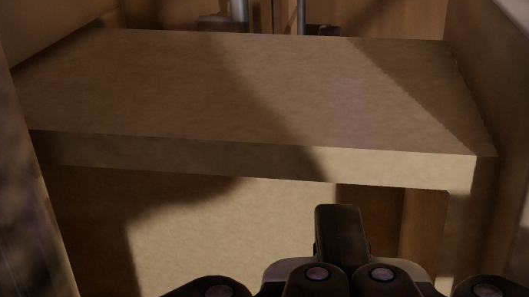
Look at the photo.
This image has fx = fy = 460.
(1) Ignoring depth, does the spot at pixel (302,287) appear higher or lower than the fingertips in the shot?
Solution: lower
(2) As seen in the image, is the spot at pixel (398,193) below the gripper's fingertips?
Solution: no
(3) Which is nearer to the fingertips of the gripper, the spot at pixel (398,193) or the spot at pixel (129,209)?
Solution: the spot at pixel (398,193)
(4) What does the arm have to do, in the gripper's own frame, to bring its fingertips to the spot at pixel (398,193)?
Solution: 1.3 inches to the right, 0.6 inches down and 3.1 inches forward
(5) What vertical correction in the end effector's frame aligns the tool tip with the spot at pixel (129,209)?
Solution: 1.2 inches down
